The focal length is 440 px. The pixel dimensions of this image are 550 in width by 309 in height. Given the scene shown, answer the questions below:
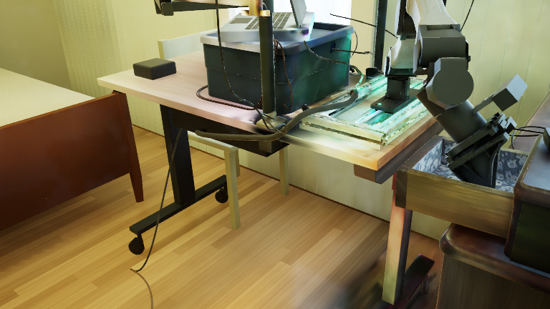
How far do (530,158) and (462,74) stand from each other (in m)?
0.18

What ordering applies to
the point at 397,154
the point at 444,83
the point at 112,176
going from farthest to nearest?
the point at 112,176 → the point at 397,154 → the point at 444,83

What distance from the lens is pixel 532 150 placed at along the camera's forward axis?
0.72 metres

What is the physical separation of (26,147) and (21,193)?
209 mm

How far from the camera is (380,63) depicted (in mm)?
1565

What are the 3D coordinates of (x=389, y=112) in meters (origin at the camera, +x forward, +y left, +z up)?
(1.203, -0.310, 0.114)

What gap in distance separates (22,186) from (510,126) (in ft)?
6.42

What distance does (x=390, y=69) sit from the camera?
1.18 metres

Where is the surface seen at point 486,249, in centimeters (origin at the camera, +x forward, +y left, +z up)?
(68.2, -32.6, -14.6)

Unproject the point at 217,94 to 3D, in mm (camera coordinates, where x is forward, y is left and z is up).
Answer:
(1449, 188, 198)

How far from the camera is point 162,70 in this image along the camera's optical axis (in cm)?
168.2

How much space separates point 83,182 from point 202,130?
3.219 ft

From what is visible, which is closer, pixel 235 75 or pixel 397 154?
pixel 397 154

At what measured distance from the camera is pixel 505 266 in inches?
25.62

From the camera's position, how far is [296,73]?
127.8cm

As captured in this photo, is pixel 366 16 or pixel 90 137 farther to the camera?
pixel 90 137

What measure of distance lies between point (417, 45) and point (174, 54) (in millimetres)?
1597

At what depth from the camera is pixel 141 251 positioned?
6.709 feet

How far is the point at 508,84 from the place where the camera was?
64.2 centimetres

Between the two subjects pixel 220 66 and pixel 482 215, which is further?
pixel 220 66

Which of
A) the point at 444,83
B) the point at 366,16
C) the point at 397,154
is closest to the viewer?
the point at 444,83

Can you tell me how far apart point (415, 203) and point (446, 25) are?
303 mm

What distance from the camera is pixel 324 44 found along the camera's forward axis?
134.9 cm
